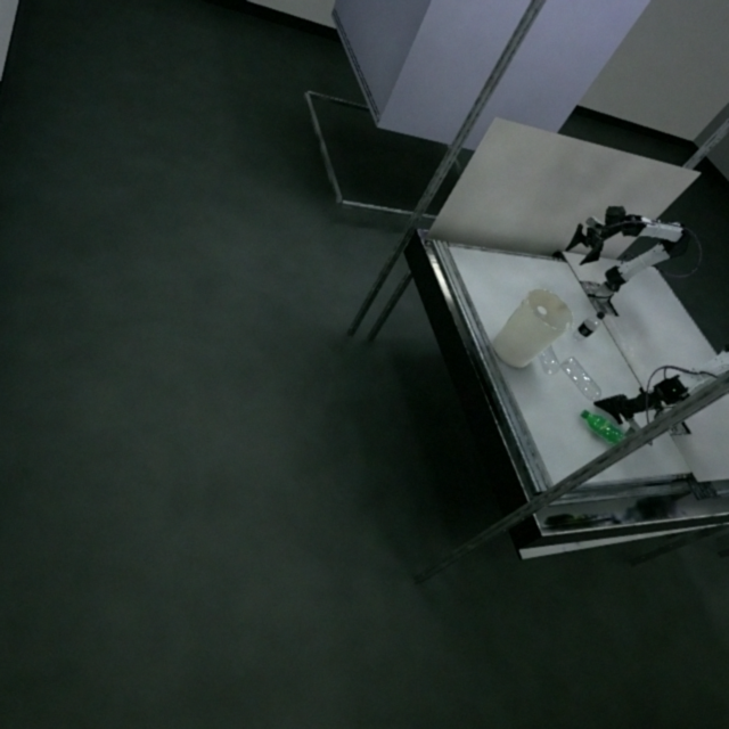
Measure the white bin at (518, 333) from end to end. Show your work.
Actual span ≈ 30.2 cm
Edge pixels: (501, 358), (561, 298)
Span in pixels = √((561 - 501)² + (358 - 298)²) = 85 px
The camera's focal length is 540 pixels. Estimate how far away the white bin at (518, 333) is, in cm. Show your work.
Distance = focal length · actual span / span in pixels = 540 · 30.2 / 85 = 191.9 cm
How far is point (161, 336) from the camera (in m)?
2.426
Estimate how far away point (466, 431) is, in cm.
278.0
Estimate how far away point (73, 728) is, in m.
1.552
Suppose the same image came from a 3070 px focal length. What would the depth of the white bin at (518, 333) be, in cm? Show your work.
Distance = focal length · actual span / span in pixels = 3070 · 30.2 / 85 = 1090.8 cm
